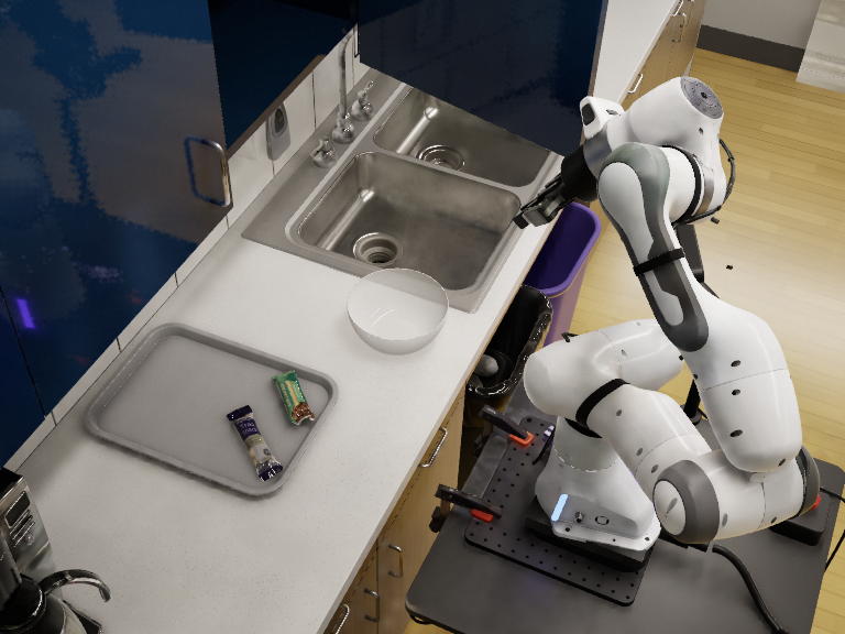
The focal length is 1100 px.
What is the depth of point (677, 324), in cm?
131.5
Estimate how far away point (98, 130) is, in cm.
123.7
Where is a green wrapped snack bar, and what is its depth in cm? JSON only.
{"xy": [296, 400], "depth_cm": 205.0}
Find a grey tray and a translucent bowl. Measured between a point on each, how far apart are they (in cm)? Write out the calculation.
Grey tray: pixel (149, 418), depth ≈ 204.4 cm
Translucent bowl: pixel (402, 318), depth ≈ 224.5 cm
Offset in the image plane ≈ 50.1 cm
Depth offset = 224.5 − 204.4 = 20.1 cm
Straight-line distance = √(offset in the image plane² + depth offset²) = √(50.1² + 20.1²) = 54.0 cm
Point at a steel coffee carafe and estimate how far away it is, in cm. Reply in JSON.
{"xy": [52, 620], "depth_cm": 157.2}
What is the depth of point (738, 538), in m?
1.920
